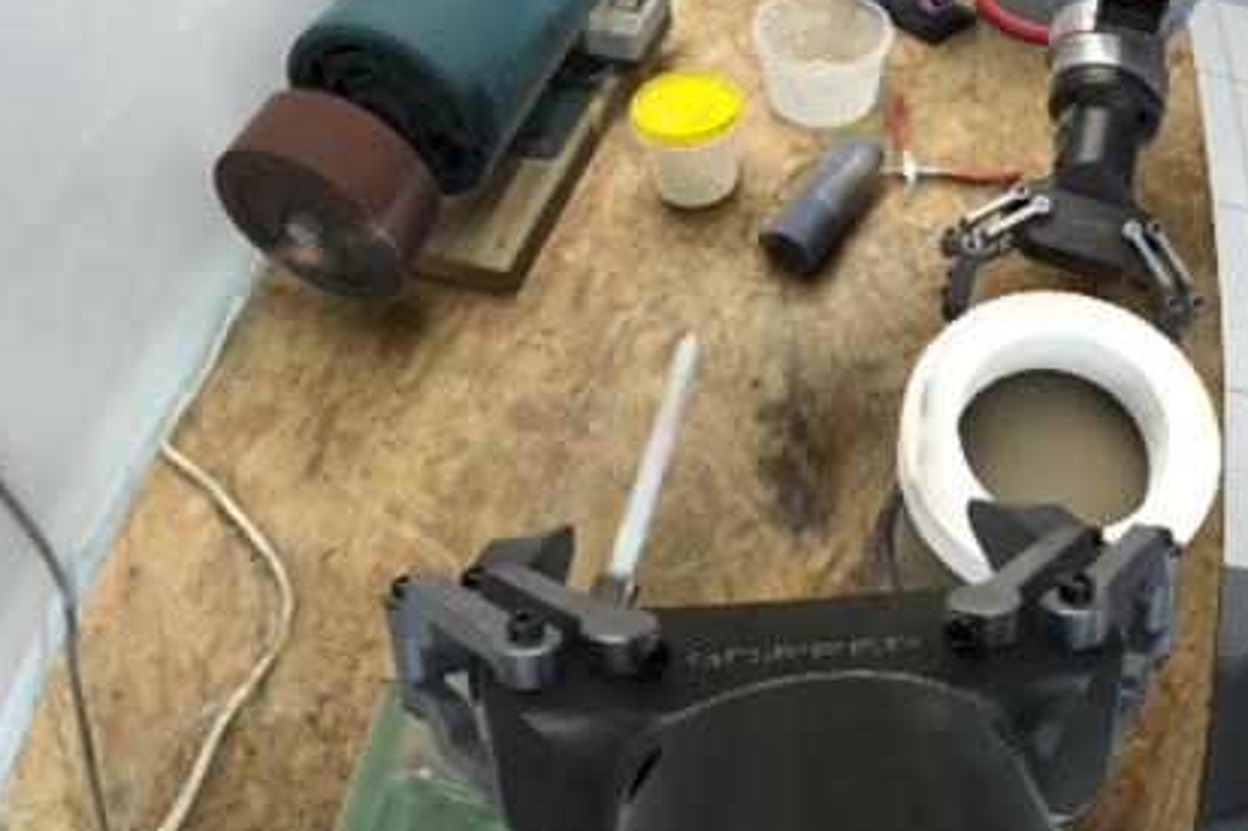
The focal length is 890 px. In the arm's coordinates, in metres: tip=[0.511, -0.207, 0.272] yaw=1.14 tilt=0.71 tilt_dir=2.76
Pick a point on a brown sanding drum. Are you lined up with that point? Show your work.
Brown sanding drum: at (349, 222)
Going straight down, the gripper lands at: (783, 697)
Error right in the picture ≈ -0.235 m
Error up in the picture ≈ 0.252 m
Picture right, in the arm's axes = (cos(yaw), sin(yaw)) = (cos(1.14), sin(1.14)) = (0.418, 0.909)
Picture up, in the arm's axes = (-sin(yaw), cos(yaw)) = (-0.909, 0.418)
Move = error right × picture right + error up × picture up = -0.235 × (0.418, 0.909) + 0.252 × (-0.909, 0.418) = (-0.327, -0.108) m
New position = tip + move = (0.511, -0.207) + (-0.327, -0.108) = (0.184, -0.315) m
Distance to move = √((-0.327)² + (-0.108)²) = 0.344 m
Lined up (within 0.02 m)? 0.344 ≥ 0.02, so no
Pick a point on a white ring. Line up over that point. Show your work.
White ring: at (1149, 391)
Going straight down, the gripper lands at: (783, 697)
Error right in the picture ≈ 0.139 m
Error up in the picture ≈ 0.050 m
Picture right, in the arm's axes = (cos(yaw), sin(yaw)) = (cos(1.14), sin(1.14)) = (0.418, 0.909)
Picture up, in the arm's axes = (-sin(yaw), cos(yaw)) = (-0.909, 0.418)
Move = error right × picture right + error up × picture up = 0.139 × (0.418, 0.909) + 0.050 × (-0.909, 0.418) = (0.013, 0.147) m
New position = tip + move = (0.511, -0.207) + (0.013, 0.147) = (0.524, -0.060) m
Distance to move = √(0.013² + 0.147²) = 0.148 m
Lined up before moving (within 0.02 m)? 0.148 ≥ 0.02, so no
